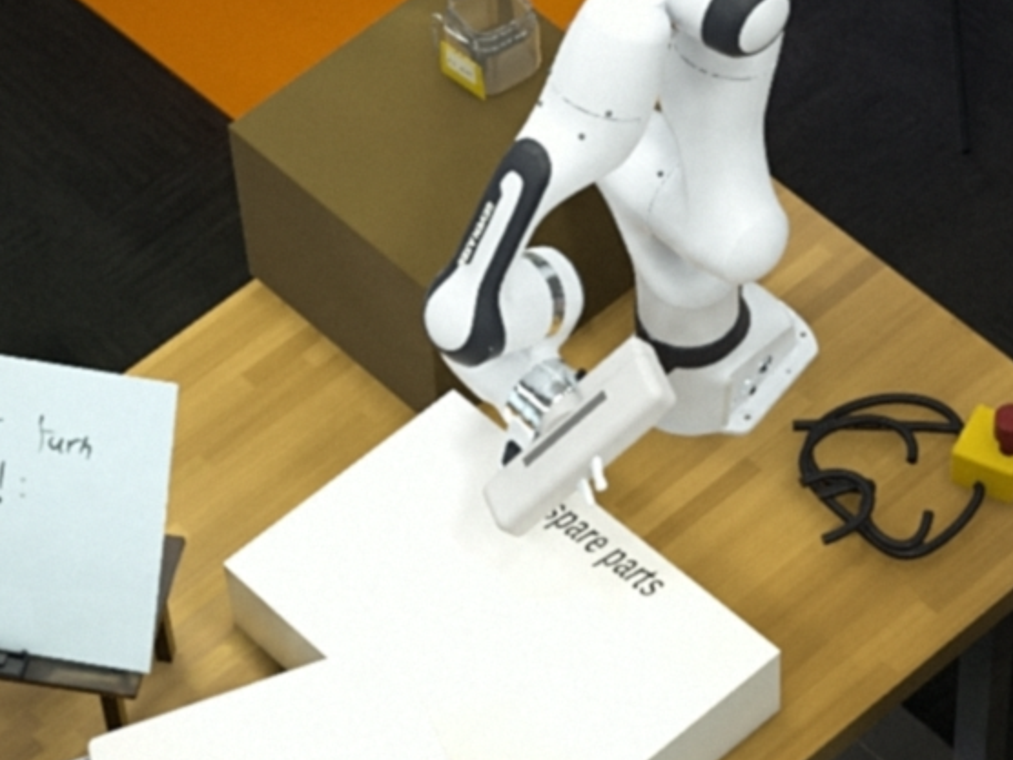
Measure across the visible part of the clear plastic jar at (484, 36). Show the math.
True size ≈ 12.0 cm
Endpoints: (441, 59), (533, 12)
Size in the image = √((533 − 441)² + (59 − 12)²) = 103 px
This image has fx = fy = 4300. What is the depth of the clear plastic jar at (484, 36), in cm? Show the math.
Distance from the camera = focal length × true size ÷ size in the image = 4300 × 12.0 ÷ 103 = 501.0 cm
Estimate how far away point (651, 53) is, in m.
4.258
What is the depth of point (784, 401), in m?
4.798
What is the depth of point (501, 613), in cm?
451.3
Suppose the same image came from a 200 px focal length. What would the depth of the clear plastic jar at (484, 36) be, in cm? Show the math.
Distance from the camera = focal length × true size ÷ size in the image = 200 × 12.0 ÷ 103 = 23.3 cm
